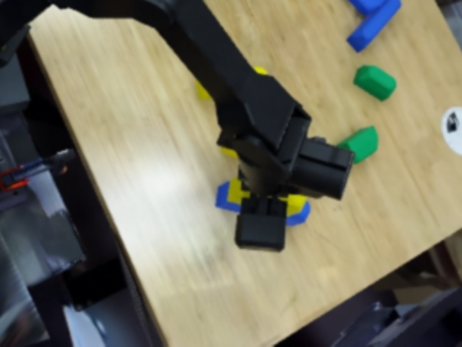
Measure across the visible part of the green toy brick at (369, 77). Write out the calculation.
Actual span ≈ 7.0 cm
Edges: (356, 69), (391, 92)
Span in the image = sqrt((391 - 356)^2 + (92 - 69)^2) = 42 px
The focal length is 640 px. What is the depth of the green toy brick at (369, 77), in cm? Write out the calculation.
Depth = focal length * actual span / span in the image = 640 * 7.0 / 42 = 106.7 cm
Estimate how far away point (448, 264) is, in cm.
158.1
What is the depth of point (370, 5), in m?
1.118
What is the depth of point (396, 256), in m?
1.026
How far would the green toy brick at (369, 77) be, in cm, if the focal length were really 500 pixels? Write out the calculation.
Depth = focal length * actual span / span in the image = 500 * 7.0 / 42 = 83.3 cm
